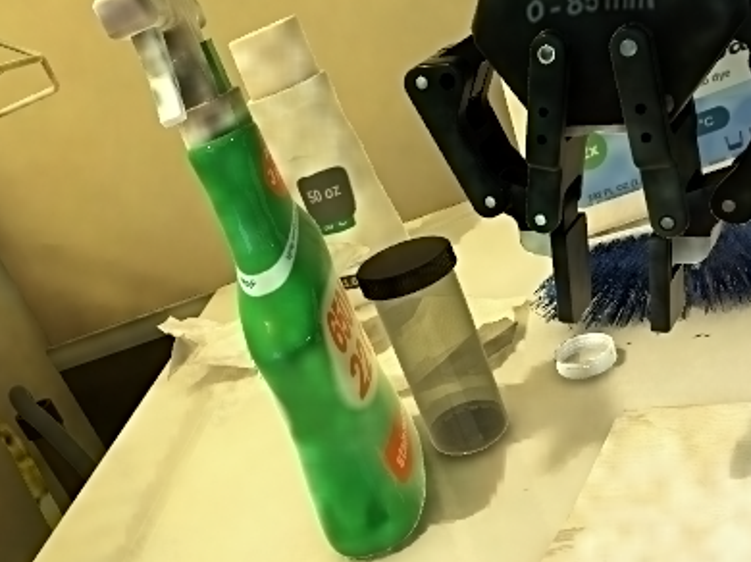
How far should the jaws open to grab the small bottle at (416, 333)?
=> 0.042 m.
